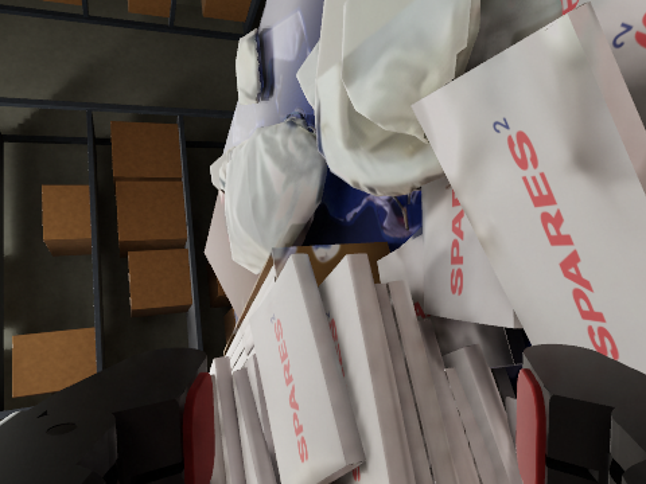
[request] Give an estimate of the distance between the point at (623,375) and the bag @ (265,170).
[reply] Roughly 65.4 cm
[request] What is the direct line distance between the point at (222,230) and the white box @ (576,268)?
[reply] Roughly 122.9 cm
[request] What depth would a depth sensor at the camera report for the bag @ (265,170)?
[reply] Roughly 75.8 cm
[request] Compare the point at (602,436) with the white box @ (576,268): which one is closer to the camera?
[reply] The point at (602,436)
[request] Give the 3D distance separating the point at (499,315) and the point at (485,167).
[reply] Roughly 11.8 cm
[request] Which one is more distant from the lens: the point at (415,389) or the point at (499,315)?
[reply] The point at (415,389)
